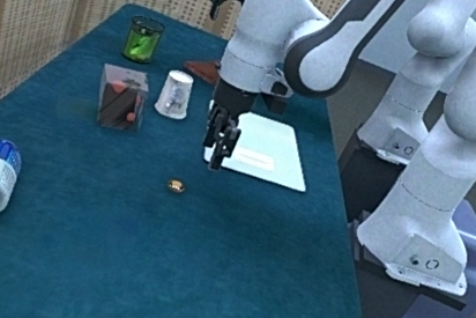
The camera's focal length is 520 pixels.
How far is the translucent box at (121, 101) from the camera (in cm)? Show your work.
Physical size ~ 12.2 cm
Opposite edges: (116, 128), (128, 69)
Size in the image = sqrt((128 - 116)**2 + (128 - 69)**2) = 60 px
Distance = focal length * physical size / size in the image = 520 * 12.2 / 60 = 105.7 cm
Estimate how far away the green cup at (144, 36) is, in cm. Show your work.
Physical size ~ 13.0 cm
Opposite edges: (136, 63), (150, 18)
Size in the image = sqrt((150 - 136)**2 + (63 - 18)**2) = 47 px
Distance = focal length * physical size / size in the image = 520 * 13.0 / 47 = 143.8 cm
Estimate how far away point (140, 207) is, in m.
0.870
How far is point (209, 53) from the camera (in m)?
1.611
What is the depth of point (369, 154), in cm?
139.6
